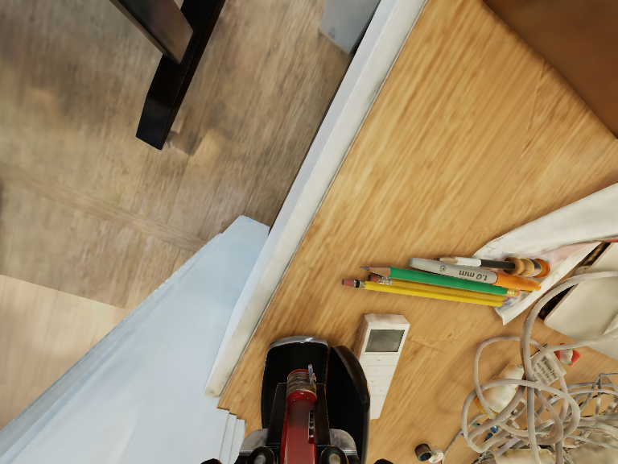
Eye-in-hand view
(1) To get my fingers lined up with the yellow pencil at <463, 292>, which way and how far do I move sideways in cm? Count left as positive.
Solution: -15.6
(2) What's the distance from the claw tips to the beaded pencil at <537, 267> in cm?
Solution: 23.5
(3) I need to know whether the long yellow pencil at <349, 282> is less than 13 centimeters from the hand's fingertips. True or false?
Solution: true
(4) What lateral correction lines the TCP up with the grey marker at <442, 267> in cm? Count left as positive.
Solution: -12.6
(5) Move the end effector until it points at the tangled cables at <558, 432> — how far in each direction, sideways and vertical in cm? Positive means left and down.
Solution: -25.3, 9.5
(6) What's the spacing between the jaw tips and the green pencil at <455, 281> in cm?
Solution: 16.5
(7) Determine if the end effector, advanced 3 centimeters along its pointing direction, would still be short of the grey marker at <442, 267>. True or false?
Solution: true
(8) Depth to the yellow pencil at <463, 292>, please. In cm, please.
Solution: 19.3
